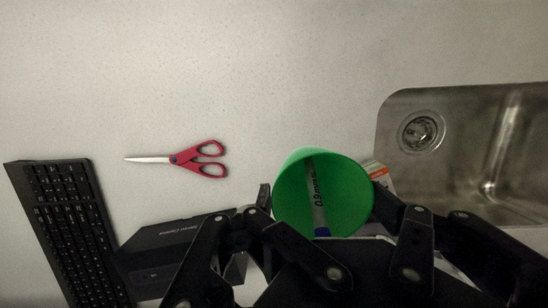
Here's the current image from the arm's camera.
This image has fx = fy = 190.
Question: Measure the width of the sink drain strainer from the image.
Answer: About 8.0 cm.

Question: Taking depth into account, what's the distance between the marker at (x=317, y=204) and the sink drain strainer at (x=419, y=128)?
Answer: About 48.8 cm.

